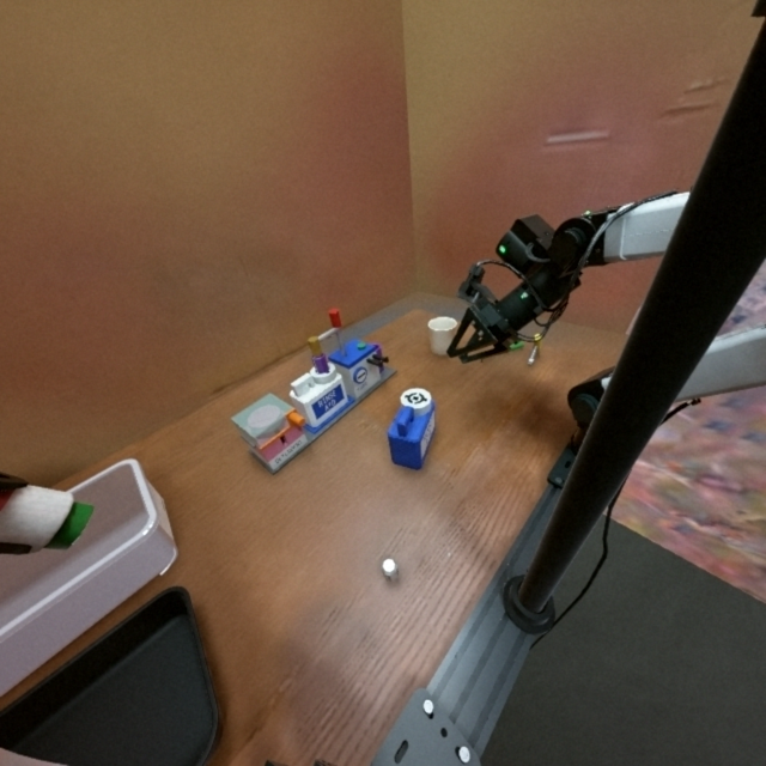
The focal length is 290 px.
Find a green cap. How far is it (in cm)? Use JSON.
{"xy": [76, 512], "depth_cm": 32.1}
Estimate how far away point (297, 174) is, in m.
0.711
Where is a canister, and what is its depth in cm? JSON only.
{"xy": [421, 426], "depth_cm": 48.8}
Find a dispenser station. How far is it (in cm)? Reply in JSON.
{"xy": [351, 359], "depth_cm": 64.0}
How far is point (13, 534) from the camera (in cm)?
27.9
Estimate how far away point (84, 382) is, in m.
0.573
